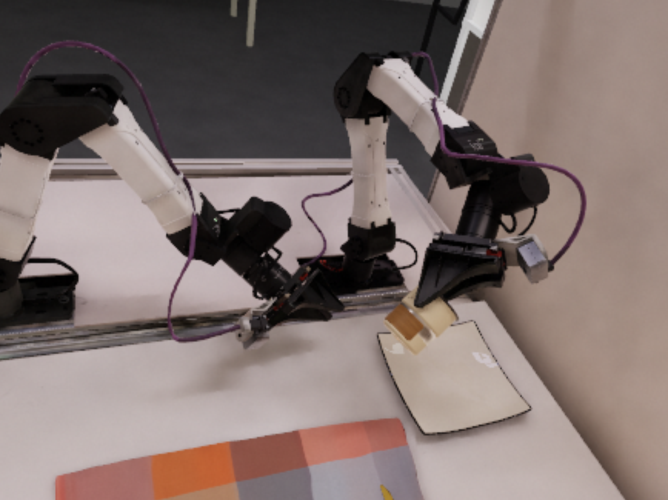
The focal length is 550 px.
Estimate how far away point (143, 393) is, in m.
0.84
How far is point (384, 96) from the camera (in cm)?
87.1
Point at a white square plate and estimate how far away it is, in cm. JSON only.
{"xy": [451, 394], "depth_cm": 95.9}
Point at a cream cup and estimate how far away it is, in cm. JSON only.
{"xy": [424, 328], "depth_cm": 74.2}
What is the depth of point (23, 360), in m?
0.84
